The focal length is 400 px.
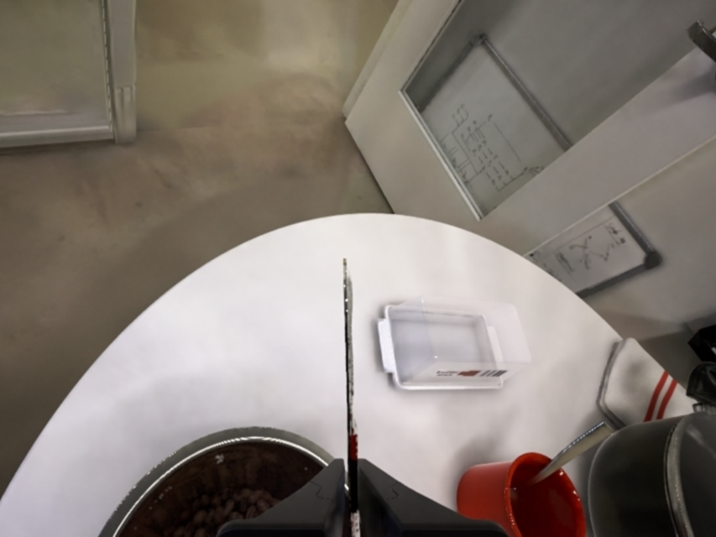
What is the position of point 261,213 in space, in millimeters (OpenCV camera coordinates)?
(-341, -192, 1385)

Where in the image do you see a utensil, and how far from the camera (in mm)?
[597, 432], 388 mm

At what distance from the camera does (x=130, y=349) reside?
353mm

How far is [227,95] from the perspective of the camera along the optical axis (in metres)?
1.58

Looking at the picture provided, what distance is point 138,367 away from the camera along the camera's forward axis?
0.35m

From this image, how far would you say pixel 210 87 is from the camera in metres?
1.55

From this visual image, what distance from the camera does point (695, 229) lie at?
1107 millimetres

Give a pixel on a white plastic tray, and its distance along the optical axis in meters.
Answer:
(391, 361), 0.451 meters

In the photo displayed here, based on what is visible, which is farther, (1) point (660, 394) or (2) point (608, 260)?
(2) point (608, 260)

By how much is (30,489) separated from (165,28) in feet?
6.02

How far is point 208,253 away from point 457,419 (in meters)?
0.97

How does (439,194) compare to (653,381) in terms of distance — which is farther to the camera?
(439,194)

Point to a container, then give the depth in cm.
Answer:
[493, 352], 44.2 cm

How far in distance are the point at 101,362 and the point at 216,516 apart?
163mm

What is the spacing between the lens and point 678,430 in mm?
454

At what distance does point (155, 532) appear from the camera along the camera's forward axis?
0.945 ft

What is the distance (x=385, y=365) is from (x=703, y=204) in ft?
3.57

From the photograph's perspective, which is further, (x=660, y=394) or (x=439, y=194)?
(x=439, y=194)

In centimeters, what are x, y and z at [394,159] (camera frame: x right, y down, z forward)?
(14.1, -43.4, 160.6)

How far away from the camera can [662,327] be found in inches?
48.18
